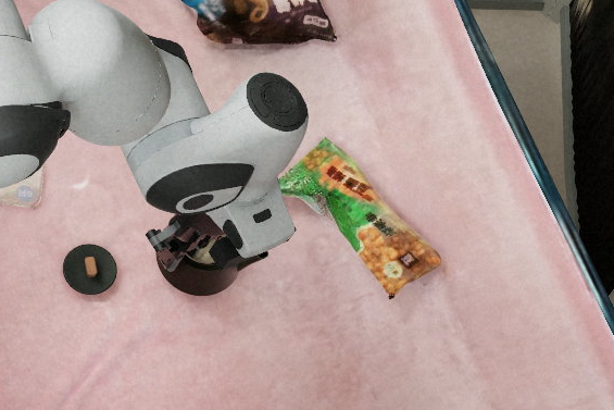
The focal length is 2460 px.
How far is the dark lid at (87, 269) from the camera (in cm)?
273.3
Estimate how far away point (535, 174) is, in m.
2.894
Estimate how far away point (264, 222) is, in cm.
253.1
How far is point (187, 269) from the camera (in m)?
2.694
